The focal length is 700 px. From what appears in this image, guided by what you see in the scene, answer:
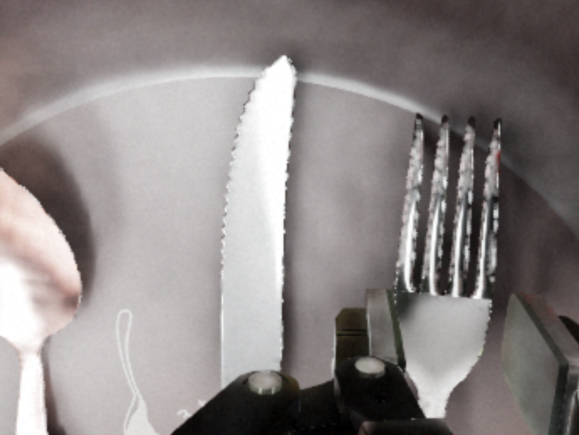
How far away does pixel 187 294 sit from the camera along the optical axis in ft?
0.619

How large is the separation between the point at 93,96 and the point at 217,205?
4.0 cm

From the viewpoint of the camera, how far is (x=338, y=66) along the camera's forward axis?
0.550 feet

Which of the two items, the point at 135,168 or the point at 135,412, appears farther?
the point at 135,412

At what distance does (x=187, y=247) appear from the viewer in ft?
0.606

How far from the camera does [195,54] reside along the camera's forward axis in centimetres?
16.9

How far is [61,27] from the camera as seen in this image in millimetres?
162

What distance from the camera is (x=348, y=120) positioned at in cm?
17.2

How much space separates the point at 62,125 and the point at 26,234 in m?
0.028

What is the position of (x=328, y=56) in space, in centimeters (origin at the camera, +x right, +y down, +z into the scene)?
(0.9, -3.8, 16.6)

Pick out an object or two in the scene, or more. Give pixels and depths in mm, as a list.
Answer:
- knife [266,222]: 176 mm
- fork [459,318]: 168 mm

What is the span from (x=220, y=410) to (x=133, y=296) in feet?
0.281

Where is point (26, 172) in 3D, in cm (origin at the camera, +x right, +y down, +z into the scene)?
(-6.6, -1.1, 18.2)

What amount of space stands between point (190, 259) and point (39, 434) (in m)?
0.065

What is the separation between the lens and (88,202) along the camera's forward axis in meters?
0.183

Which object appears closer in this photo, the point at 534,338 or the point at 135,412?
the point at 534,338

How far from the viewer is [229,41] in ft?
0.545

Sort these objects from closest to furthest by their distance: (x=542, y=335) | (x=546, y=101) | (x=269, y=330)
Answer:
(x=542, y=335) < (x=546, y=101) < (x=269, y=330)
